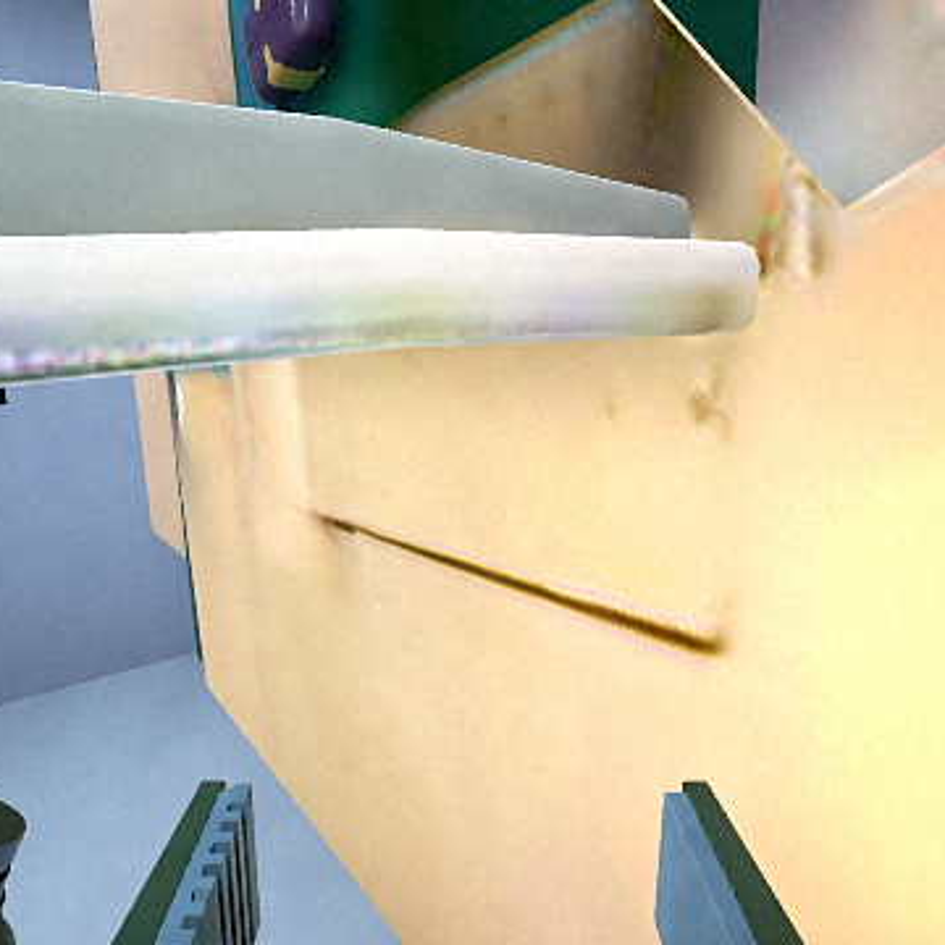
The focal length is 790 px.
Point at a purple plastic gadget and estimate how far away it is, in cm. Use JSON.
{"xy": [282, 51], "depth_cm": 51.4}
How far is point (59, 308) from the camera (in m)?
0.134
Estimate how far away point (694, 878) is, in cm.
9.9
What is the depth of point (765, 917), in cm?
9.0
